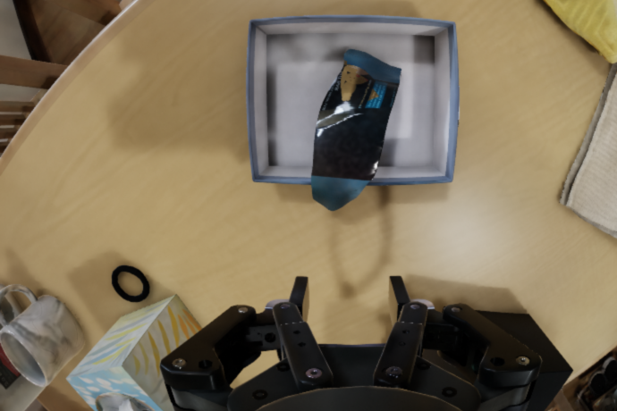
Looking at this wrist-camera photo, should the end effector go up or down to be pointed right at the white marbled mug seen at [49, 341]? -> Camera frame says down.
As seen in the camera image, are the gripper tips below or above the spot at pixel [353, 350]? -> In the camera image, the gripper tips are above the spot at pixel [353, 350].
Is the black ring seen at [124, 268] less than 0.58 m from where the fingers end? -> yes
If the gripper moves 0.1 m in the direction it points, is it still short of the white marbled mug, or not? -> no
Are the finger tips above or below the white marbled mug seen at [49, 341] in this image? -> The finger tips appear above the white marbled mug seen at [49, 341] in the image.
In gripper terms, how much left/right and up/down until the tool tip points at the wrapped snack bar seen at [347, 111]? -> 0.000 m left and 0.111 m up in the end effector's frame.
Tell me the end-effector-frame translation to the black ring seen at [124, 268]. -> Measured from the fingertips in the gripper frame, the black ring seen at [124, 268] lies 0.252 m left, 0.055 m down and 0.126 m forward.
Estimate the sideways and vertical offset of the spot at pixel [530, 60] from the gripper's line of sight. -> That's 0.182 m right and 0.169 m up.
